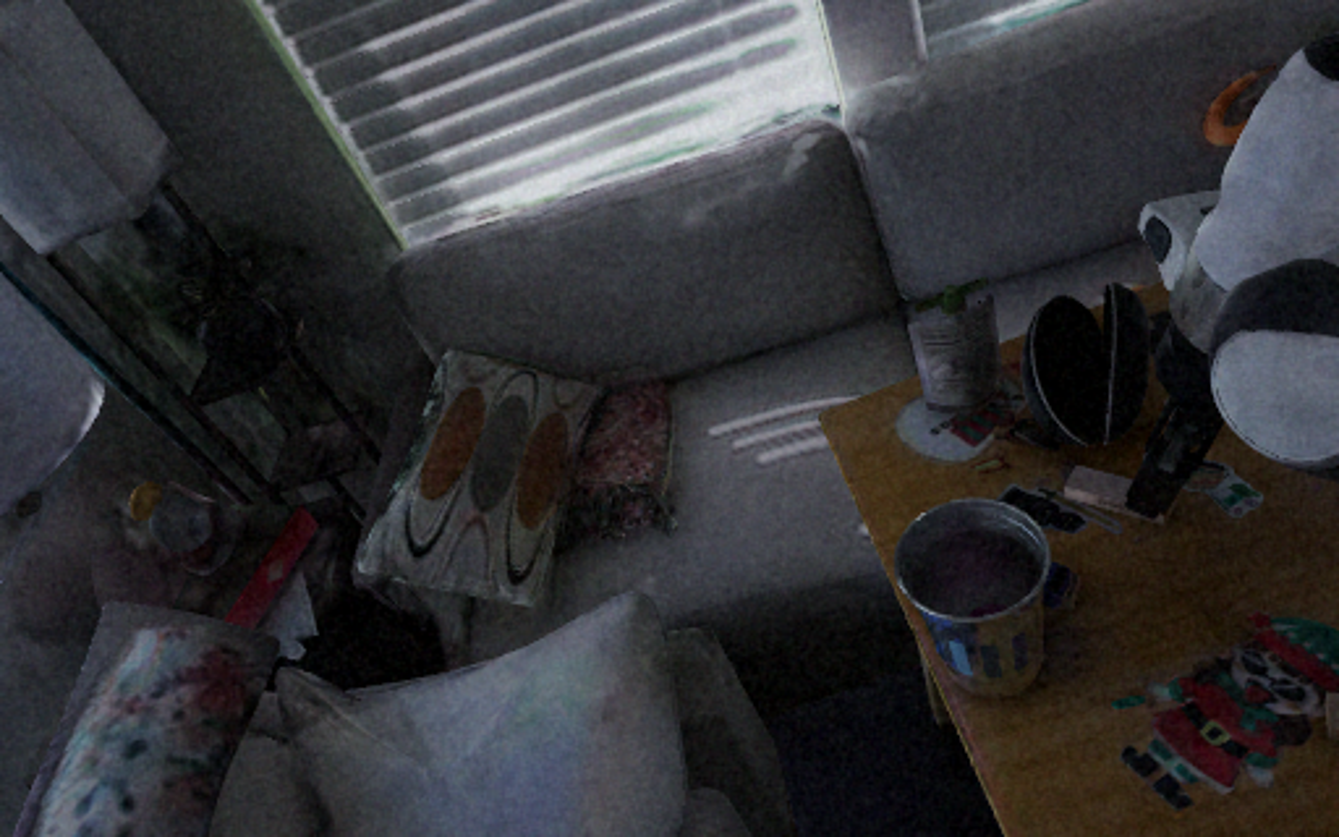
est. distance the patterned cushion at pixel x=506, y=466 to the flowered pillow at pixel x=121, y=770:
0.69 m
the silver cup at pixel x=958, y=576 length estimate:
0.13 m
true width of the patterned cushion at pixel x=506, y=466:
0.28 m
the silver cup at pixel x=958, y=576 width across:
0.08 m
